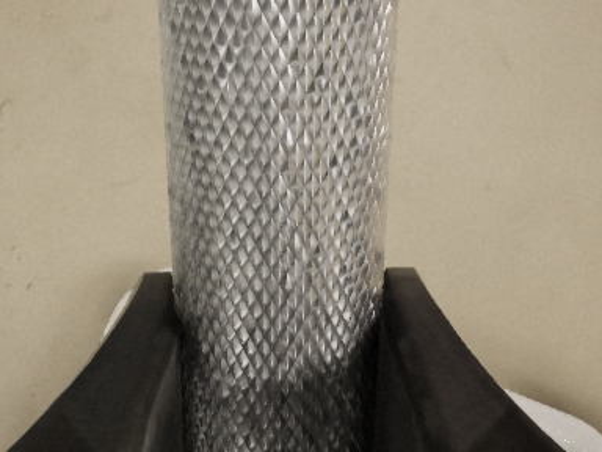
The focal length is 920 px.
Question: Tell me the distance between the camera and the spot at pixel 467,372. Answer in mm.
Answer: Around 96 mm.

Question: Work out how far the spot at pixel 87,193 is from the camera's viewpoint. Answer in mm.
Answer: Around 385 mm.

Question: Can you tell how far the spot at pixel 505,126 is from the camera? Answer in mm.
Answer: Around 342 mm.

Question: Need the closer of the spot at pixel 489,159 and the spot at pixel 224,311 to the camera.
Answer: The spot at pixel 224,311.

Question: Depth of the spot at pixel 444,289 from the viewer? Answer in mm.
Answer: Around 334 mm.

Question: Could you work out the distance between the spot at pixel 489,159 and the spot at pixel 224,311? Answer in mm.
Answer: Around 256 mm.

